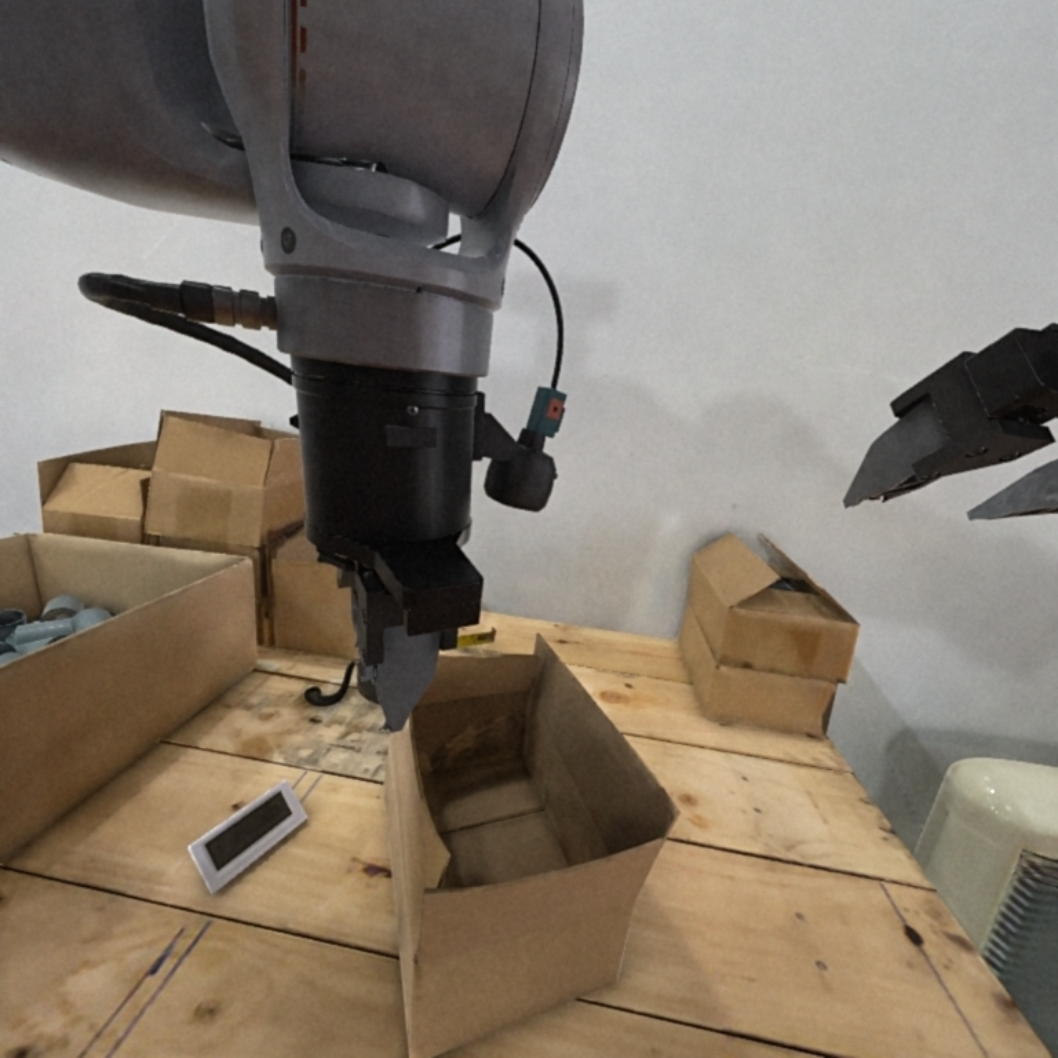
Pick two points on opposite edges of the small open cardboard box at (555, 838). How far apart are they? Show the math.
True size ≈ 16.3 cm
Edges: (390, 854), (672, 827)
Apparent size = √((672 - 390)² + (854 - 827)²) = 283 px
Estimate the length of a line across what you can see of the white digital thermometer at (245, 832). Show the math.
True size ≈ 3.1 cm
Edges: (234, 815), (261, 855)
Apparent size = √((261 - 234)² + (855 - 815)²) = 48 px
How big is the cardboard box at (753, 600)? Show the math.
True size ≈ 18.4 cm
Edges: (689, 590), (852, 616)
Apparent size = √((852 - 689)² + (616 - 590)²) = 165 px
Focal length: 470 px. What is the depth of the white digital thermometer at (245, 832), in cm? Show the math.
Distance from the camera = focal length × true size / apparent size = 470 × 3.1 / 48 = 30.4 cm
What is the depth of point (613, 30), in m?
0.499
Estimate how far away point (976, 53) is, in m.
0.468
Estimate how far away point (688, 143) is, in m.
0.516
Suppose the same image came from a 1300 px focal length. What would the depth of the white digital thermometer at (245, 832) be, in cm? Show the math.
Distance from the camera = focal length × true size / apparent size = 1300 × 3.1 / 48 = 84.0 cm
